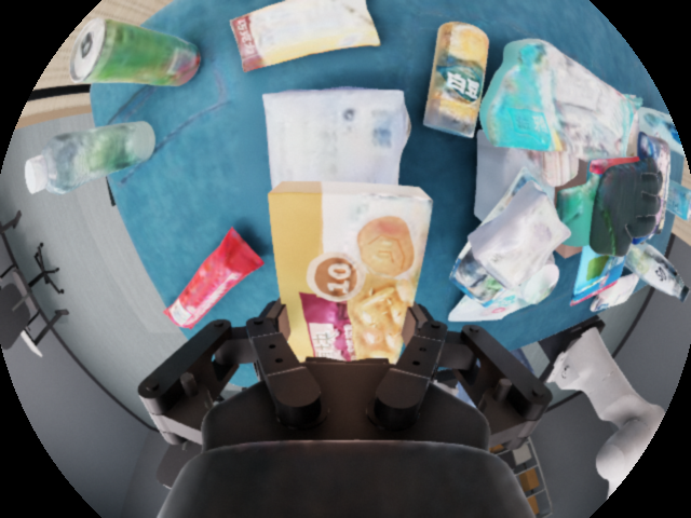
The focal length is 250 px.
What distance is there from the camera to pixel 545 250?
0.166m

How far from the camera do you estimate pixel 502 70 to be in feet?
0.485

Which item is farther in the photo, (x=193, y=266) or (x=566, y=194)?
(x=193, y=266)

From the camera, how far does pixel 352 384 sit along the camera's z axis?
70 millimetres

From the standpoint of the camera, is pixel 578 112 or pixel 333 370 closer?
pixel 333 370

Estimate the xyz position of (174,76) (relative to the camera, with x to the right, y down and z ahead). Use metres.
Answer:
(-0.175, -0.187, 0.156)

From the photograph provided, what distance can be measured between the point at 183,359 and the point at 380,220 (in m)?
0.099

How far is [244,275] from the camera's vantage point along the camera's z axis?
0.281m

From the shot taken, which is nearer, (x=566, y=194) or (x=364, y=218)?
(x=364, y=218)

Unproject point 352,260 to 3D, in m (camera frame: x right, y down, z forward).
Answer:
(0.003, 0.001, 0.116)

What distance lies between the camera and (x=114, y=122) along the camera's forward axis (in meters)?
0.198

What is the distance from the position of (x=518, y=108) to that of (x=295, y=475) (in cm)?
25.3

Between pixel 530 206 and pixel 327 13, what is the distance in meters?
0.245

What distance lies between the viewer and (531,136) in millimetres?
151

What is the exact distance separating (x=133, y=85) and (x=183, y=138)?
0.130m

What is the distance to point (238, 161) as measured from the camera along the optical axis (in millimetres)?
246

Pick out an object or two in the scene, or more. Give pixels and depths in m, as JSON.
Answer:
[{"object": "green can", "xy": [168, 62], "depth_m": 0.133}, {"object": "black glove", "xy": [597, 204], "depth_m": 0.154}, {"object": "teal plastic package", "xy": [530, 114], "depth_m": 0.144}]

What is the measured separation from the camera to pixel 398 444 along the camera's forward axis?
0.084 feet
